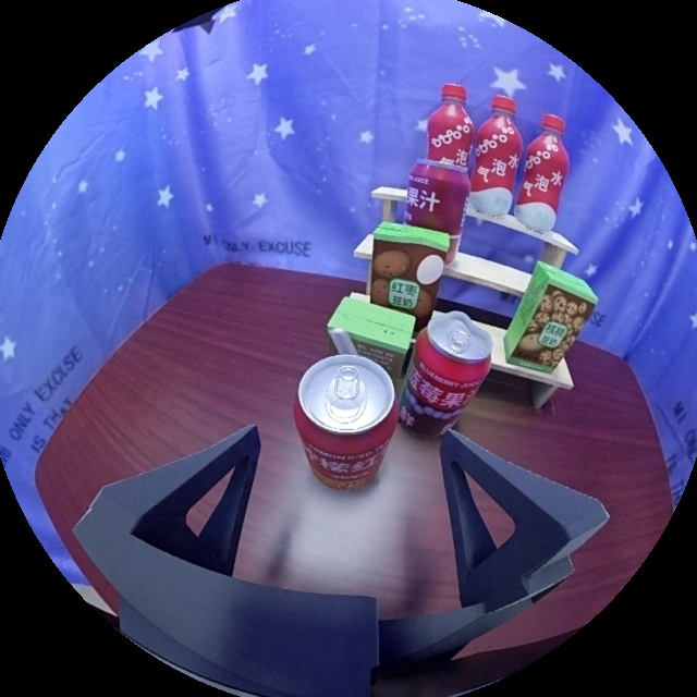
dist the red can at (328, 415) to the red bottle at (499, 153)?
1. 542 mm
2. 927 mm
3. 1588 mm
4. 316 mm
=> 4.
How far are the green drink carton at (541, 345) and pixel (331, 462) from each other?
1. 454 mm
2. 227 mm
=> 2.
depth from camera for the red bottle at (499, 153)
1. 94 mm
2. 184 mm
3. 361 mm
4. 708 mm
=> 2.
